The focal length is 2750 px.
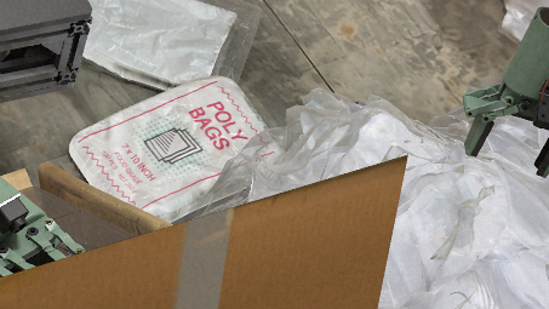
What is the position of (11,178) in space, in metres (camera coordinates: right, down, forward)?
(-0.304, 0.028, 3.182)

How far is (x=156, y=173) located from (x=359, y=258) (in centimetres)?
98.1

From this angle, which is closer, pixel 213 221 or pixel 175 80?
pixel 213 221

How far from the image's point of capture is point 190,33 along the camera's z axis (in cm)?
366.4

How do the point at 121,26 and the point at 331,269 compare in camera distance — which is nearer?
the point at 331,269

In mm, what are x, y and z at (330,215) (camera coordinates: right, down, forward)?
(50, 54, 2458)

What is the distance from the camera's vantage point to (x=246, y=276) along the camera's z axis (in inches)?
96.28

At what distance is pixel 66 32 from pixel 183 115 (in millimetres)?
385

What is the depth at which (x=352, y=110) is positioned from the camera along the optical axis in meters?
3.317

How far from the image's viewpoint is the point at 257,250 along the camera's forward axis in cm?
243.1

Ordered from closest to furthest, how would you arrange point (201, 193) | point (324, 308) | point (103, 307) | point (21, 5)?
1. point (103, 307)
2. point (324, 308)
3. point (21, 5)
4. point (201, 193)

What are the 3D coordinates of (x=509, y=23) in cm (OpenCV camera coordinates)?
(32.8, -18.3, 383.0)

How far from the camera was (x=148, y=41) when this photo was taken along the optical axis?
142.99 inches

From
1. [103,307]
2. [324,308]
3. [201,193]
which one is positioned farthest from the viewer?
[201,193]

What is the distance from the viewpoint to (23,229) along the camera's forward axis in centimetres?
243.4

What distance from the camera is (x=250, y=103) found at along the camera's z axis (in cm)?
358.2

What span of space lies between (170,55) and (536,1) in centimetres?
56.0

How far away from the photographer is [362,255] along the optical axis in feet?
8.266

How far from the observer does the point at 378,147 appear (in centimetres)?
327.2

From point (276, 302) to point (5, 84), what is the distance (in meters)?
0.816

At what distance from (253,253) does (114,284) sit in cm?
14.4

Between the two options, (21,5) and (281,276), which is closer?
(281,276)

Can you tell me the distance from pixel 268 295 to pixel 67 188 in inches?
27.21
